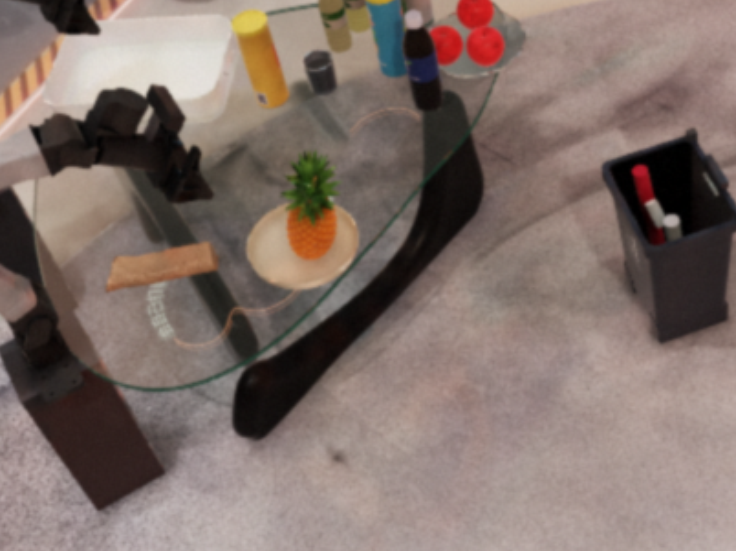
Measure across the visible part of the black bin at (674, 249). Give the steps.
Real size ≈ 38.8 cm
Edge pixels: (648, 148), (718, 323)
Size in the image = √((718 - 648)² + (323 - 148)²) = 188 px
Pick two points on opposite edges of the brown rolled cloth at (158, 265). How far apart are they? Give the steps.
Real size ≈ 18.3 cm
Edge pixels: (109, 275), (215, 254)
Size in the image = √((215 - 109)² + (275 - 254)²) = 108 px
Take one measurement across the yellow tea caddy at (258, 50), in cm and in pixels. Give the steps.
Real size ≈ 20.7 cm
Edge pixels: (245, 11), (278, 107)
Size in the image = √((278 - 245)² + (107 - 11)²) = 102 px
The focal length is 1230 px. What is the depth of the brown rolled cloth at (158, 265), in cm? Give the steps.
Distance from the camera = focal length × real size / size in the image = 1230 × 18.3 / 108 = 208.4 cm
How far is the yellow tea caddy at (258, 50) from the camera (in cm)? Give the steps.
Distance from the camera = focal length × real size / size in the image = 1230 × 20.7 / 102 = 249.6 cm
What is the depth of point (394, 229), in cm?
271.9
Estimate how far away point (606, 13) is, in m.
3.132
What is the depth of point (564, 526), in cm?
221.1
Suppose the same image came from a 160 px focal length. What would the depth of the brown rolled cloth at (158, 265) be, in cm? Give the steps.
Distance from the camera = focal length × real size / size in the image = 160 × 18.3 / 108 = 27.1 cm
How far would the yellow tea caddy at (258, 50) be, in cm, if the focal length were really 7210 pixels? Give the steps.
Distance from the camera = focal length × real size / size in the image = 7210 × 20.7 / 102 = 1463.2 cm
